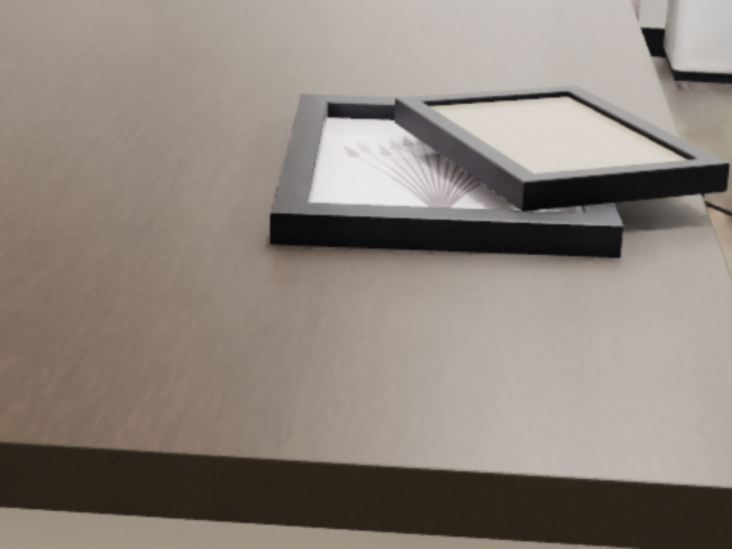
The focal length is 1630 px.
For this image, determine the depth of point (288,102). (Unit: cm) A rough figure will do. Digits only.
94

For this image, determine the depth of point (46,543). (Unit: cm) A rough figure will do. Digits only.
57

For this image, determine the depth of point (504,359). (Unit: cm) A rough figure will do. Digits only.
60

For this image, determine the depth of point (40,20). (Unit: cm) A rough figure will do. Digits only.
112

